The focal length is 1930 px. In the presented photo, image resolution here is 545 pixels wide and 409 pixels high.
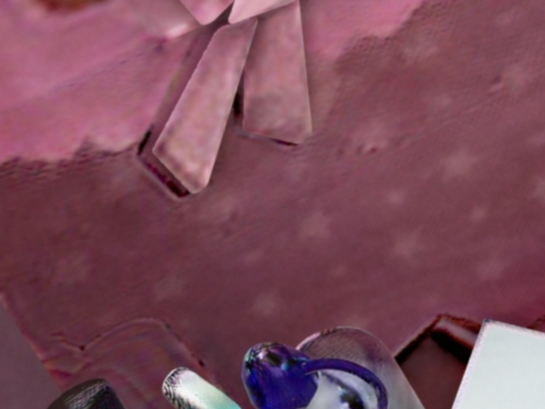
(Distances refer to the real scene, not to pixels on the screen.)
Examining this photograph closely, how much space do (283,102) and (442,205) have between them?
53 mm

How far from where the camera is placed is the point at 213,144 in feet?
1.330

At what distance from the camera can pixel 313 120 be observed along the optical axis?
41.2 cm

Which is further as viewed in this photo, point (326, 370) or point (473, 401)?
point (473, 401)

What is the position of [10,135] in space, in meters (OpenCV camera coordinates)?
(-0.054, -0.014, 0.403)

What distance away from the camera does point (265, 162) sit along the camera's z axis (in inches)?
16.45

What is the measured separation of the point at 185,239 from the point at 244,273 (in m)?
0.018

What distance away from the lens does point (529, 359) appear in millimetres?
430

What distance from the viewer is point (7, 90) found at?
0.394 meters

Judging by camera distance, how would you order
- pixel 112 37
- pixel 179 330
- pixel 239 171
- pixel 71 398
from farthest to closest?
pixel 179 330, pixel 239 171, pixel 112 37, pixel 71 398

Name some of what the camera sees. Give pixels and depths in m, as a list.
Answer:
- dark blue utensil (283, 386): 0.354 m

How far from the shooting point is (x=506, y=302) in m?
0.460

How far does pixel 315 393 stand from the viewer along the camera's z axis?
0.357 m

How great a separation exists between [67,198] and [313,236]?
0.187 ft

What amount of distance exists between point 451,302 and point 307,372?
0.115m

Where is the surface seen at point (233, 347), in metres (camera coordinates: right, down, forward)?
(-0.009, 0.034, 0.456)

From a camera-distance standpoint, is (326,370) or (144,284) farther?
(144,284)

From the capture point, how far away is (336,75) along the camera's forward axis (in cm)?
40.4
